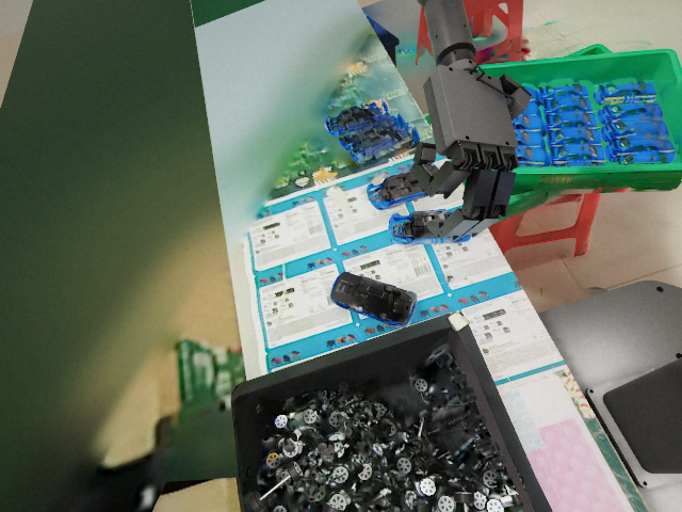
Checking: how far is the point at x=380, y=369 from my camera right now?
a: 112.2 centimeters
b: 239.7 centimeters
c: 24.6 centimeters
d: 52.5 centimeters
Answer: d
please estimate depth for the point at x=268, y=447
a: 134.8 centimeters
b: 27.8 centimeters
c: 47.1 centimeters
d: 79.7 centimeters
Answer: c
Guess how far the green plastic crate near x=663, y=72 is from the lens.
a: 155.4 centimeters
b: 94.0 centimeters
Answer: b
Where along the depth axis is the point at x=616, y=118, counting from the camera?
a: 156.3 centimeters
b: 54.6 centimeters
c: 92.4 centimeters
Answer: c
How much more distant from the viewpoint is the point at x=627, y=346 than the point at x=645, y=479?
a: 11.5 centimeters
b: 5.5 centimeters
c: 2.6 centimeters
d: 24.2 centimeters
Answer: a
